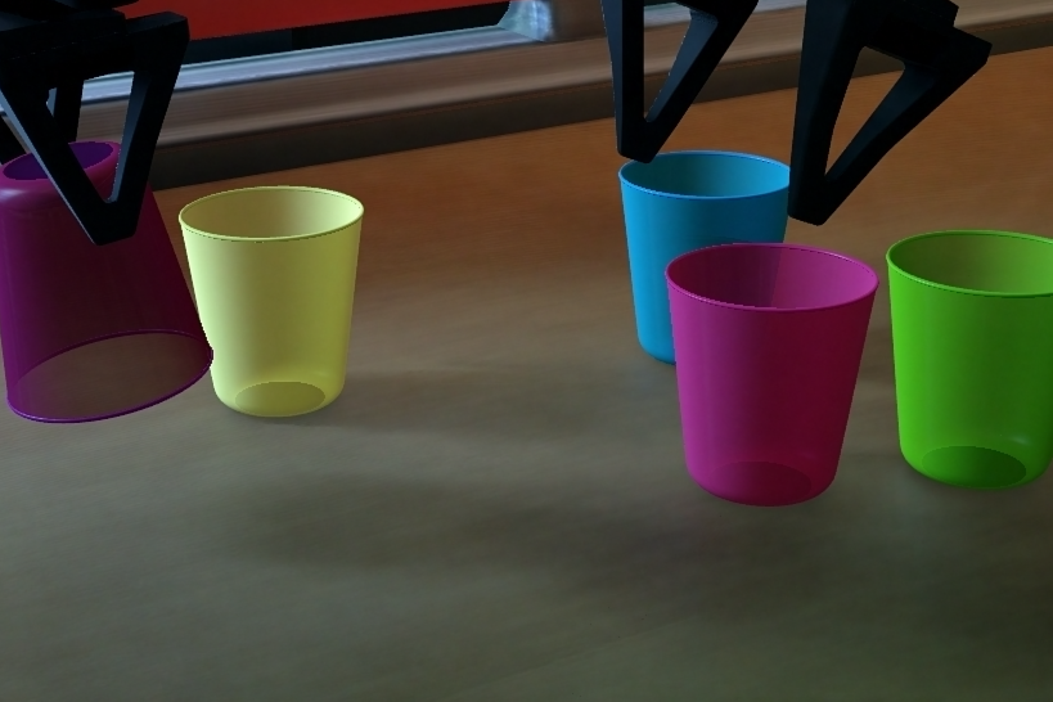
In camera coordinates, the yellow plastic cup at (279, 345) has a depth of 75.4 centimetres.
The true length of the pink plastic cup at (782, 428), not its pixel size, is 10.5 centimetres.
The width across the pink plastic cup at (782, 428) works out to 6.4 centimetres.
